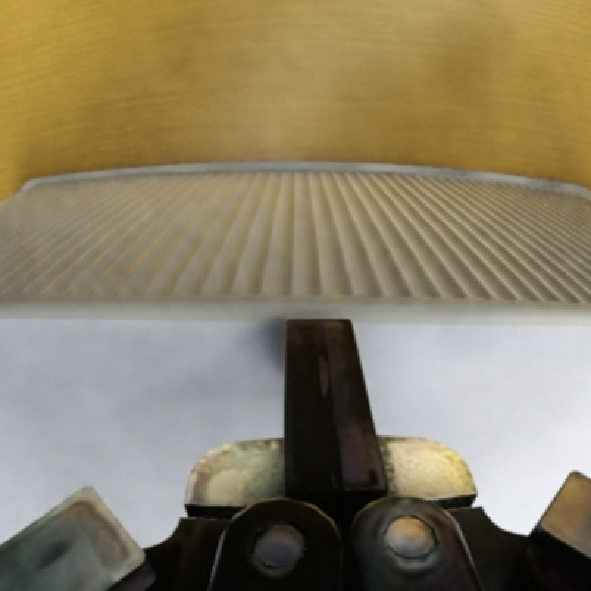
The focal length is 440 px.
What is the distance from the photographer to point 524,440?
0.343 ft

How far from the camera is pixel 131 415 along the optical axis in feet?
0.322

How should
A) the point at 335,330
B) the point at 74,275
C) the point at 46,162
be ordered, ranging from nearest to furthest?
the point at 335,330 → the point at 74,275 → the point at 46,162

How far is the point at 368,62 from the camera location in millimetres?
204

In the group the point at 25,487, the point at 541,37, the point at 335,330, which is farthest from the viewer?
the point at 541,37

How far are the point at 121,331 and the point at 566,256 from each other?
0.417 ft

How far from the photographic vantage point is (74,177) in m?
0.225

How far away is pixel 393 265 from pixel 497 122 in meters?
0.169

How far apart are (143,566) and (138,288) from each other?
2.76 inches

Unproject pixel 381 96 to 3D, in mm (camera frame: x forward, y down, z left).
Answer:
(212, -105, -45)

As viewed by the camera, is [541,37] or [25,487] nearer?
[25,487]

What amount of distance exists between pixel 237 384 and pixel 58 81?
0.718 feet

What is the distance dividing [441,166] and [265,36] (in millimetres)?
118

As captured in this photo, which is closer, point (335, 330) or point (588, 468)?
point (335, 330)

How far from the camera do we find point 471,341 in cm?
8.5

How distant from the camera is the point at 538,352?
0.285 ft

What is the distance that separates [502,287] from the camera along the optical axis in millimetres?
94

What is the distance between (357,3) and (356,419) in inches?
8.56

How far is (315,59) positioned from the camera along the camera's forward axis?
8.03 inches

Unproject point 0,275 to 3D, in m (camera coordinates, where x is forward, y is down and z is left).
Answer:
(0.101, -0.006, 0.080)

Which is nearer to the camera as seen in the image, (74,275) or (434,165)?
(74,275)

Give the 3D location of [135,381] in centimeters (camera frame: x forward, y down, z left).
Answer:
(9.1, 1.9, 3.6)

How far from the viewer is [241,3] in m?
0.191
